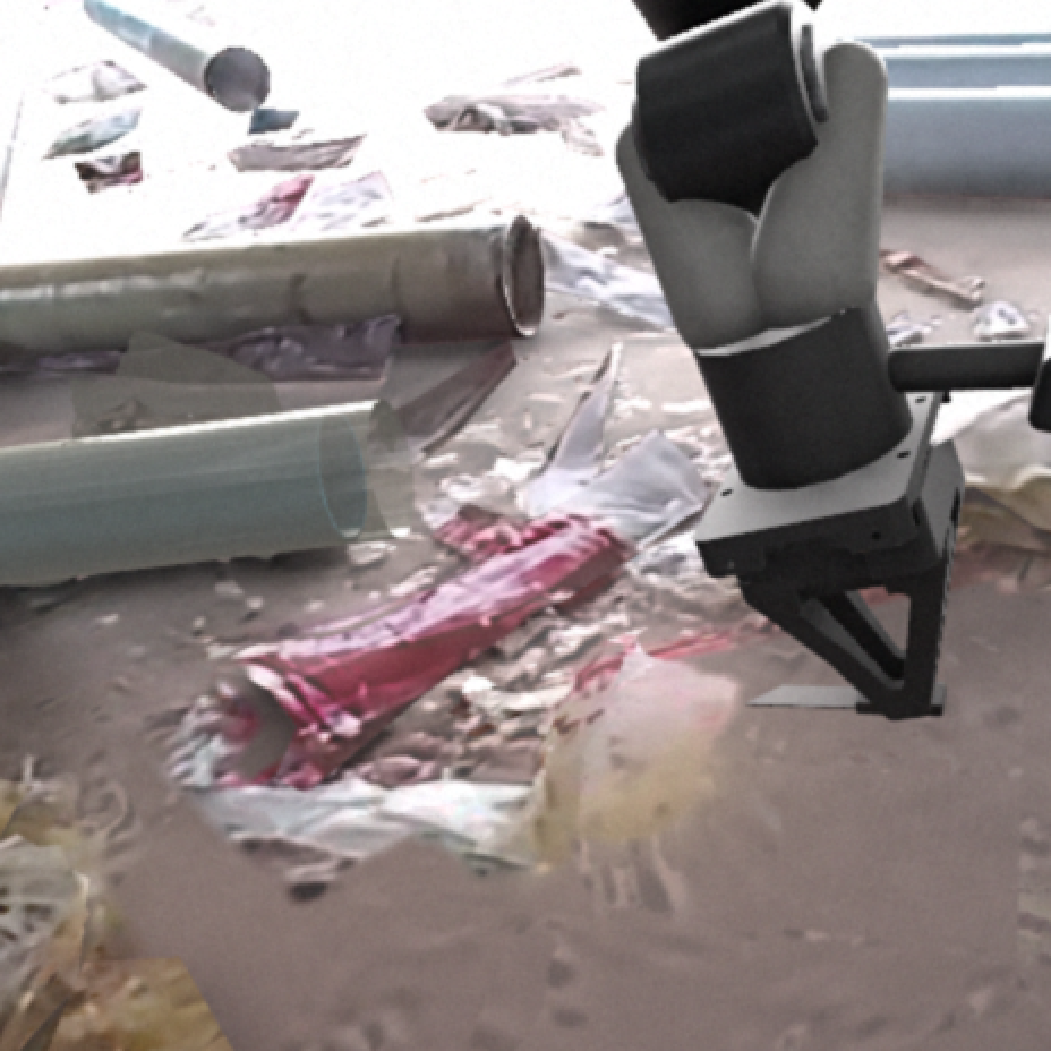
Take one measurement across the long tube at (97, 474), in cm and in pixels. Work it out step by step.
Actual span ≈ 11.7 cm
Edges: (86, 380), (110, 573)
Span in the image = √((110 - 86)² + (573 - 380)²) = 194 px
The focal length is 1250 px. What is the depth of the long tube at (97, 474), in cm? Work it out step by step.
Distance from the camera = focal length × actual span / span in the image = 1250 × 11.7 / 194 = 75.4 cm
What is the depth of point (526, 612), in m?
0.655
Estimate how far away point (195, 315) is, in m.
0.991
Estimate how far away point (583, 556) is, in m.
0.698
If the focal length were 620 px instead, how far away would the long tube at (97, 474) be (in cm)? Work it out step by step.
Distance from the camera = focal length × actual span / span in the image = 620 × 11.7 / 194 = 37.4 cm
